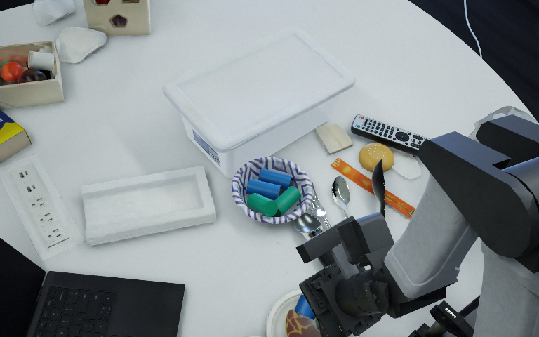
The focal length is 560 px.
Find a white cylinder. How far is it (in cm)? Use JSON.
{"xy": [42, 64], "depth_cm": 113.5}
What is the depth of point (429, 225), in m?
0.534
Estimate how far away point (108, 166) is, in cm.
107.5
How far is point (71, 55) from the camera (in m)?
1.238
